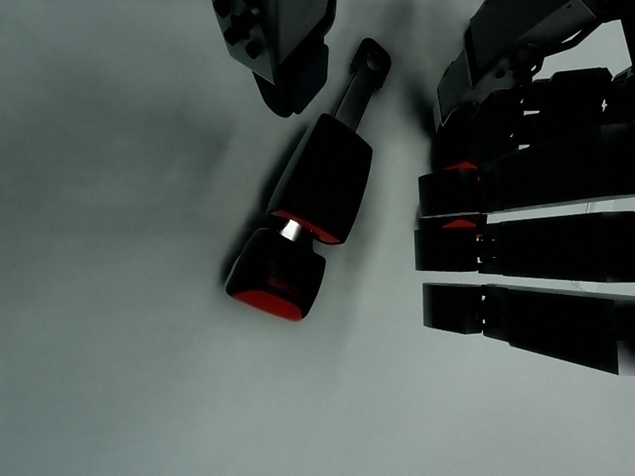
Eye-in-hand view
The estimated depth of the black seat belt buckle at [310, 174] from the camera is 6 inches.
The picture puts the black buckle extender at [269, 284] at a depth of 6 inches.
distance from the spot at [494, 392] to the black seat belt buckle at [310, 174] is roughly 13 inches
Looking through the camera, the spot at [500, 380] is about 12 inches away.
